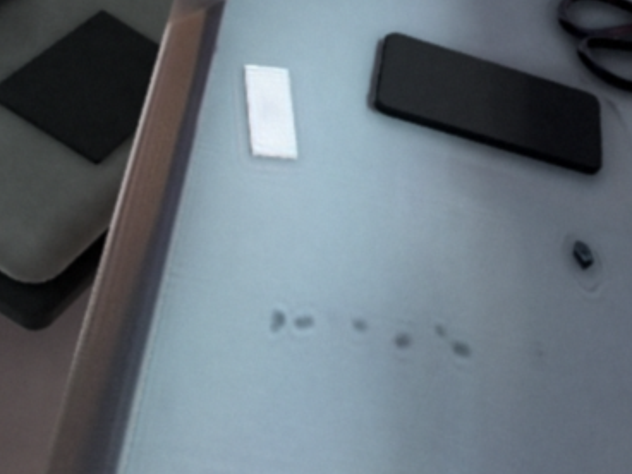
distance from camera to the black phone at <552, 109>: 642 mm
distance from camera to the spot at <74, 69>: 1227 mm
distance from camera to the white paper label at <268, 122>: 586 mm
distance from camera to the spot at <150, 28>: 1306 mm
distance from camera to the spot at <275, 103>: 596 mm
